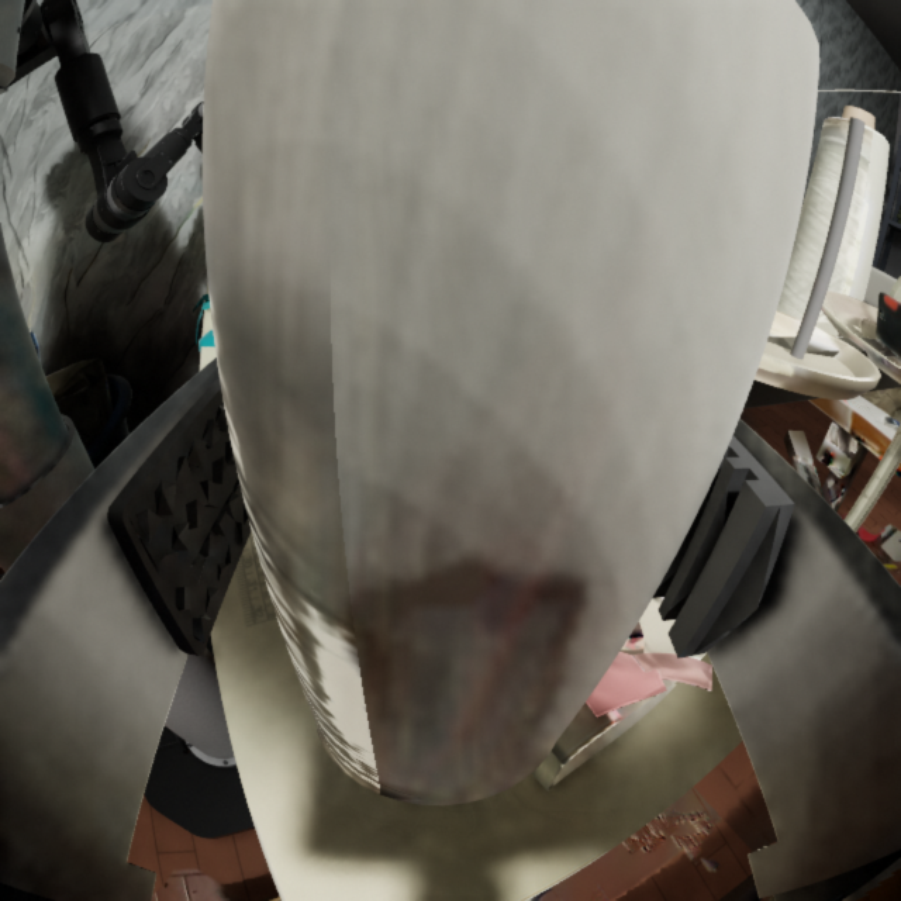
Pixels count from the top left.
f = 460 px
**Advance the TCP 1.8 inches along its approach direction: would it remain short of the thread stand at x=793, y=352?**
Yep

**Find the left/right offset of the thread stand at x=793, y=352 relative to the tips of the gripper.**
Right 5.2 inches

